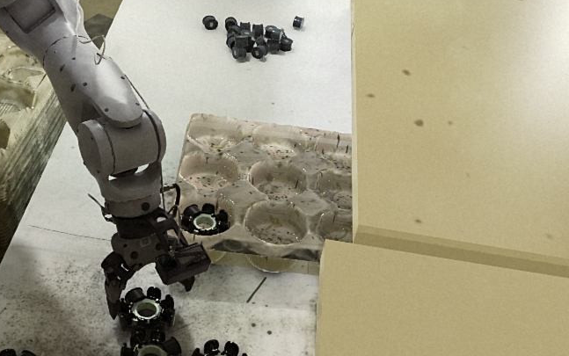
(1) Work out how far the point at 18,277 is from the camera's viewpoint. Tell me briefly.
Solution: Estimated at 3.9 feet.
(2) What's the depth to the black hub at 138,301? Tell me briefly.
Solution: Maybe 3.8 feet.
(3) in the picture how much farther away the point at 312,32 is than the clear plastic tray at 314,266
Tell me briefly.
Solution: It's 2.4 feet deeper.
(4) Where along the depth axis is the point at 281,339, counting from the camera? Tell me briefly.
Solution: Maybe 3.8 feet.
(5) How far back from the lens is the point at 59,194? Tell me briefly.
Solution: Approximately 4.4 feet.
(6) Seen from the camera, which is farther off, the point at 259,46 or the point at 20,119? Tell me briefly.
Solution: The point at 259,46 is further away.
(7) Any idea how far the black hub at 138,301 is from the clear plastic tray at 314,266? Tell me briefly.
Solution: roughly 0.9 feet
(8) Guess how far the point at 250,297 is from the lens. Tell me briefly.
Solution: 4.0 feet from the camera.
